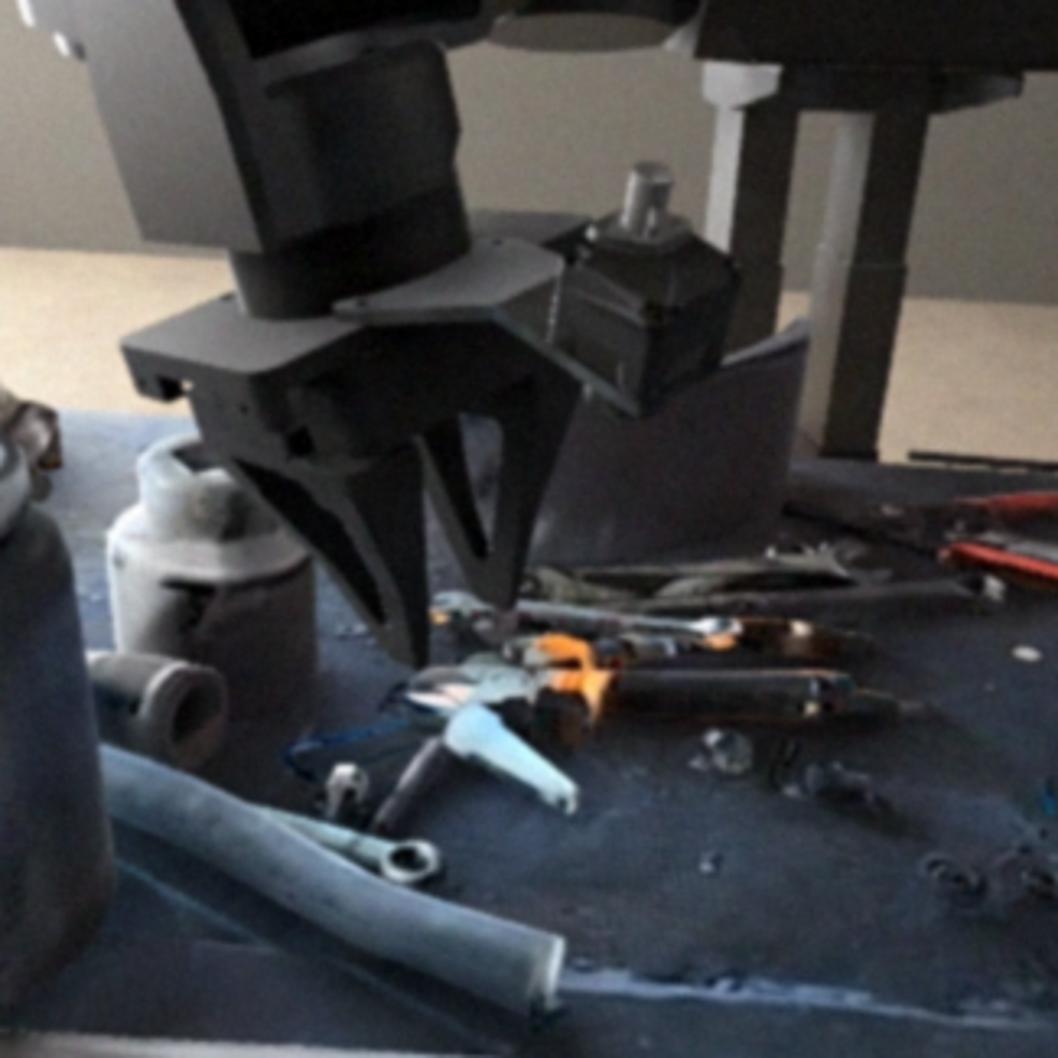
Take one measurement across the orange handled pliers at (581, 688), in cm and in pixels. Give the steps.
Real size ~ 13.2 cm
Opposite edges: (401, 701), (820, 672)
Size in pixels = sqrt((820 - 401)**2 + (701 - 672)**2) = 420 px
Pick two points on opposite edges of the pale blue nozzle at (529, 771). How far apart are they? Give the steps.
Real size ~ 4.5 cm
Opposite edges: (452, 719), (579, 804)
Size in pixels = sqrt((579 - 452)**2 + (804 - 719)**2) = 153 px
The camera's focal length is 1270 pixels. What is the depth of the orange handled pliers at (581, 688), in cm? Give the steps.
Depth = focal length * real size / size in pixels = 1270 * 13.2 / 420 = 39.9 cm
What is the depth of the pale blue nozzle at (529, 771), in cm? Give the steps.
Depth = focal length * real size / size in pixels = 1270 * 4.5 / 153 = 37.4 cm
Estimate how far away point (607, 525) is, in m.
0.50
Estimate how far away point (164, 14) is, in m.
0.24
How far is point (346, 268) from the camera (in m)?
0.27
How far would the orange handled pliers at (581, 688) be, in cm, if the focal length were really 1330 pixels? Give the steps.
Depth = focal length * real size / size in pixels = 1330 * 13.2 / 420 = 41.8 cm
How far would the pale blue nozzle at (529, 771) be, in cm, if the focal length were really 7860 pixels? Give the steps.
Depth = focal length * real size / size in pixels = 7860 * 4.5 / 153 = 231.2 cm
